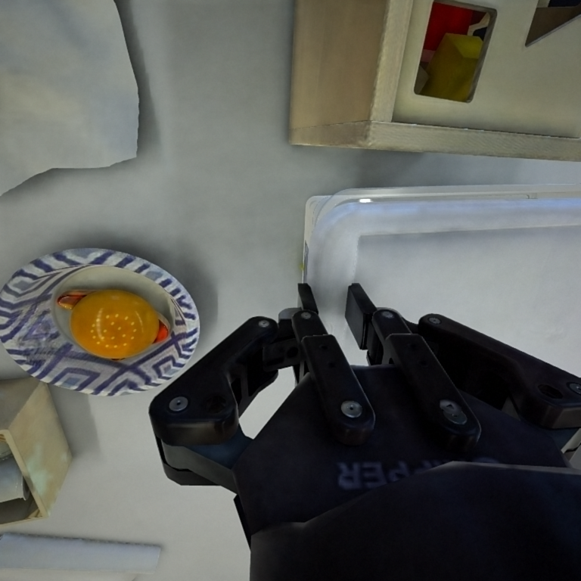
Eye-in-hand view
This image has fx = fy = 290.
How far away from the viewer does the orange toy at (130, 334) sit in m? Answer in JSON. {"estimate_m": 0.261}
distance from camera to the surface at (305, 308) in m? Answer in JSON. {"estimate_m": 0.138}
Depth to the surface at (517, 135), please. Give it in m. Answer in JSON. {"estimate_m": 0.146}
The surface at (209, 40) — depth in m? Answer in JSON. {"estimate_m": 0.209}
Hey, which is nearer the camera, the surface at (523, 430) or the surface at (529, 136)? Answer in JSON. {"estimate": "surface at (523, 430)"}
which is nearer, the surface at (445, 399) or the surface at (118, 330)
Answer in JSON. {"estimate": "surface at (445, 399)"}
